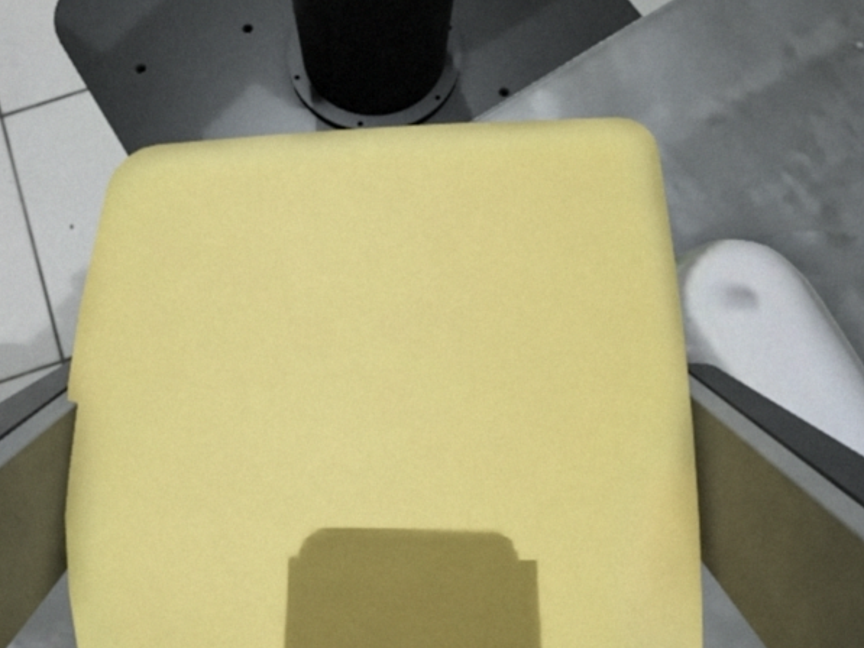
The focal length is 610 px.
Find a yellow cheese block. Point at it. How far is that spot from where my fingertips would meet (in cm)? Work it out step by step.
Where the fingertips would meet: pixel (389, 425), depth ≈ 8.7 cm
Yellow cheese block: pixel (301, 505), depth ≈ 7.0 cm
Ahead = object depth - fingertip depth = 7.0 - 8.7 = -1.7 cm
Right of the fingertips ≈ -1.0 cm
Down from the fingertips ≈ 0.8 cm
Distance = sqrt(ahead^2 + right^2 + down^2) = sqrt((-1.7)^2 + (-1.0)^2 + 0.8^2) = 2.1 cm
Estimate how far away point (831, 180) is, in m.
0.181
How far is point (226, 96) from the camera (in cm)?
67.4
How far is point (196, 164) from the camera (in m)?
0.080
